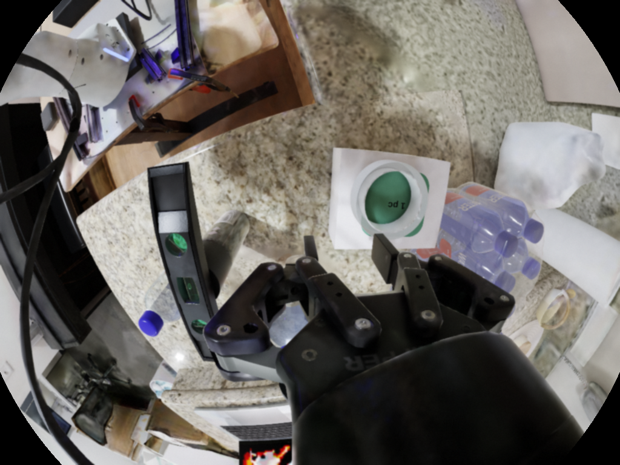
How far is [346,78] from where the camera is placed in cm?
29.4

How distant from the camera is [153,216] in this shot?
165 mm

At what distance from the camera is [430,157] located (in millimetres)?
344

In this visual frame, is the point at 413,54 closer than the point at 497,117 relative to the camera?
Yes

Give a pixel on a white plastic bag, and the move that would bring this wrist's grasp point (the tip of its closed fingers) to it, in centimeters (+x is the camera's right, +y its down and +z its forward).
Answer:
[528, 156], offset (31.2, -12.6, 6.1)

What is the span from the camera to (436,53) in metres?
0.27

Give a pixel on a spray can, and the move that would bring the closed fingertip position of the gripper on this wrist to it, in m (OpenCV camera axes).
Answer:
[237, 226], offset (-0.125, -0.017, 0.137)

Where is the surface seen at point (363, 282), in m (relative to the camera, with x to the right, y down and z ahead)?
(0.101, 0.094, 0.426)

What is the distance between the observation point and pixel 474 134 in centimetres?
33.0

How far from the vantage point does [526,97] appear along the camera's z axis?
11.56 inches

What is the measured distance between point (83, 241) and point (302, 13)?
1285 mm

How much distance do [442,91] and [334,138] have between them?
0.702 feet

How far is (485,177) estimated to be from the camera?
14.21 inches

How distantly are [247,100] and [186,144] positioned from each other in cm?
42.5

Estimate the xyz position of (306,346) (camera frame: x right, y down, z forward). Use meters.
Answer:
(-0.001, 0.038, 0.072)

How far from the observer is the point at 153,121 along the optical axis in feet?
2.11

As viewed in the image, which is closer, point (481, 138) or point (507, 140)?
point (507, 140)

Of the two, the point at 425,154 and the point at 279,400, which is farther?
the point at 279,400

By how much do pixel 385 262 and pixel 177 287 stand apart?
18.1 centimetres
